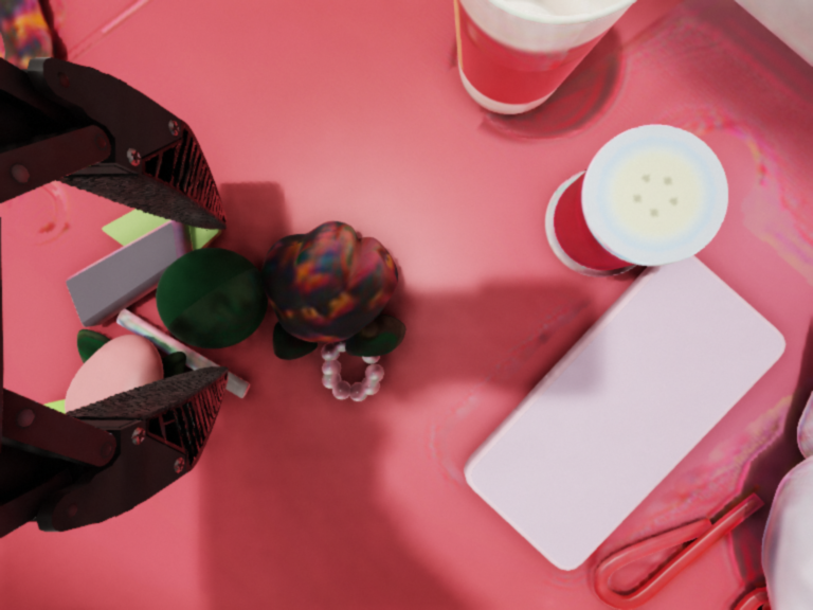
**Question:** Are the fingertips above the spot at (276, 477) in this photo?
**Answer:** Yes.

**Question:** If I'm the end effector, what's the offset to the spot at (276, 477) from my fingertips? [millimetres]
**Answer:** Head 22 millimetres to the right, 89 millimetres down and 9 millimetres forward.

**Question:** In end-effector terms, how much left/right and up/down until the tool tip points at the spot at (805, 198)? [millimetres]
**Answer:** 273 millimetres to the right and 47 millimetres up should do it.

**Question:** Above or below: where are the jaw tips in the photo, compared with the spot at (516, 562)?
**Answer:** The jaw tips appear above the spot at (516, 562) in the photo.

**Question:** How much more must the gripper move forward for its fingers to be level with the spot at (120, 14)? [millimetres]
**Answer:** About 12 millimetres.

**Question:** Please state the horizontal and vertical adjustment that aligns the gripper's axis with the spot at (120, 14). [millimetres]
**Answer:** To line the gripper up with the spot at (120, 14) in its own frame, it should move 59 millimetres to the left and 143 millimetres up.

